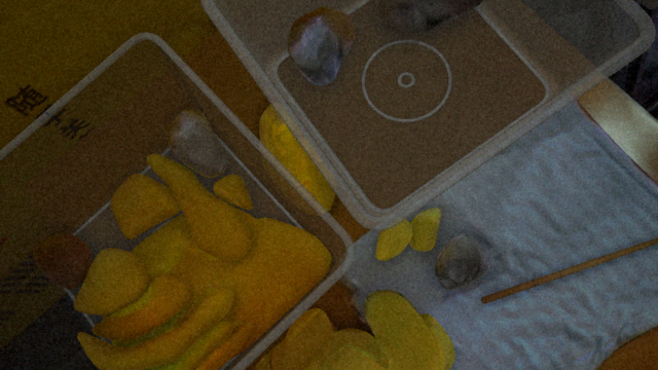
1. From this vantage point, how far off is the surface at 605,216? No need to be exact. Tell me briefly.
Somewhere near 0.51 m.
2. For this image, determine the depth of the surface at 509,282. No need to be exact. Answer in a sentence.
It's roughly 0.50 m from the lens.
3. If I drew a straight line from the surface at 344,367 to the surface at 114,366, how long would it be? No need to be exact. Tell me briefly.
Roughly 0.23 m in a straight line.
4. From this vantage point, how far off is the surface at 474,246? No need to be exact. Tell me briefly.
Roughly 0.49 m from the viewpoint.
5. Depth to the surface at 583,162, please. No need to be exact. Answer in a sentence.
Its depth is about 0.52 m.
6. For this image, is the surface at 114,366 less than 0.3 m away from the camera? (yes/no)
No
7. Tell me the distance from the viewpoint to the surface at 451,197. No need to be exact. Tell me briefly.
Somewhere near 0.53 m.
